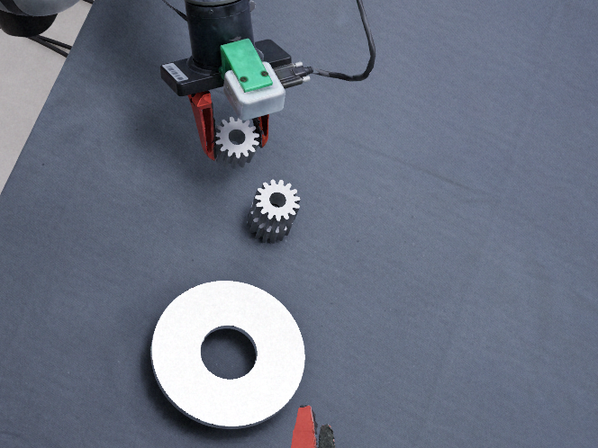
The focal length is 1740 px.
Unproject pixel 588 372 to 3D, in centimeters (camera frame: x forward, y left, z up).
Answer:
(163.2, -27.1, -14.0)

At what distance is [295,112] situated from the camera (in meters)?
1.692

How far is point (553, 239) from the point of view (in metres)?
1.683

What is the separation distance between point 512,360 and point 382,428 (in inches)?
5.73

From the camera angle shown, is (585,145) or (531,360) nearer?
(531,360)

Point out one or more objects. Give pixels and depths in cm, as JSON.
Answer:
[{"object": "silver carrier plate", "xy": [170, 358], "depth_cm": 153.0}, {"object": "silver gear", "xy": [232, 127], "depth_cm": 159.2}]

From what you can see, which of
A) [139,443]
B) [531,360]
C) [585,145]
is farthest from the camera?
[585,145]

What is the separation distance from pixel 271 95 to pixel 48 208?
0.848ft

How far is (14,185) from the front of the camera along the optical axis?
160.9 cm

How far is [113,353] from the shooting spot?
1.559 m

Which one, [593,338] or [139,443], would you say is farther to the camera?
[593,338]

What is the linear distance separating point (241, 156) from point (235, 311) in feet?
0.472

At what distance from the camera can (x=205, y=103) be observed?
1550mm

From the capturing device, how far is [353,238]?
1.647 meters

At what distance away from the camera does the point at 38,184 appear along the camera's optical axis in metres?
1.614

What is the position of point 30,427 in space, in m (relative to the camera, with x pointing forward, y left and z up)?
(1.519, 0.235, -0.178)

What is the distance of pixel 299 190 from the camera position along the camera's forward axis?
1658mm

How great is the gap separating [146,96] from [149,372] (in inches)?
11.03
